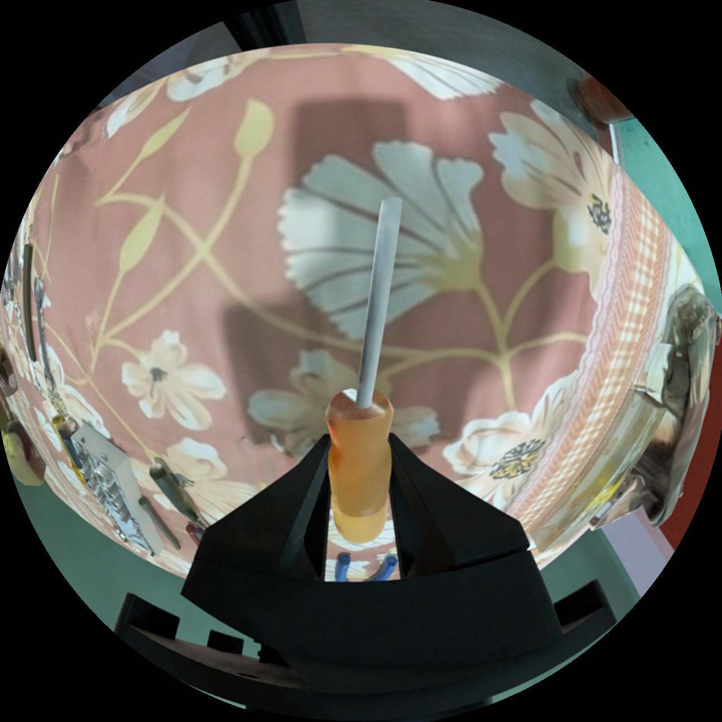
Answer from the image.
* **the orange screwdriver at (x=360, y=454) camera distance (m):** 0.085
* **the clear plastic box at (x=559, y=521) vs the surface at (x=134, y=536) nearer:** clear plastic box at (x=559, y=521)
* **the surface at (x=353, y=537) vs the surface at (x=441, y=483) nearer:** surface at (x=441, y=483)
* **proximity winner the surface at (x=469, y=498) vs the surface at (x=312, y=524):** surface at (x=469, y=498)
